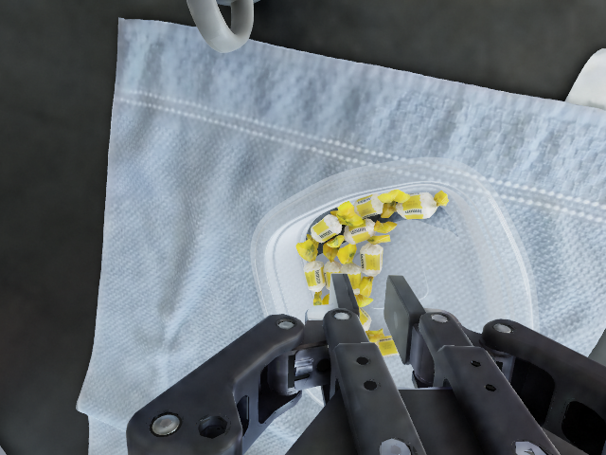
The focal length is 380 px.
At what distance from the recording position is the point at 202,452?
0.240 ft

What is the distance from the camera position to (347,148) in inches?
11.03

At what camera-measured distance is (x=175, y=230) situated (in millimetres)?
343

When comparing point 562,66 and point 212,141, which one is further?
point 212,141

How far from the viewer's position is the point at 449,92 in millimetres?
252

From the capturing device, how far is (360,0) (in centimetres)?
25.6

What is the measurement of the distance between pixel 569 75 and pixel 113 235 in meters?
0.385

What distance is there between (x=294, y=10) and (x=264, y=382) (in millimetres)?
251

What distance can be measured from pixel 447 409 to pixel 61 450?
0.570 meters

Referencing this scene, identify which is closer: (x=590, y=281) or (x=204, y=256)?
(x=590, y=281)

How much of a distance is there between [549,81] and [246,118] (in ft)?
0.687

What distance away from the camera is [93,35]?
31.9 cm

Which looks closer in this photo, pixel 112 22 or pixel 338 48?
pixel 338 48

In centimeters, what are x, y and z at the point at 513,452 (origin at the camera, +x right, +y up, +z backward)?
(3.9, -4.1, -6.9)

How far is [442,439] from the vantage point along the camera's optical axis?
0.079m

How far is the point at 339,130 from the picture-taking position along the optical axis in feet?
0.914

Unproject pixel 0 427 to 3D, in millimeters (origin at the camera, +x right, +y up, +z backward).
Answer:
(-396, -262, -506)
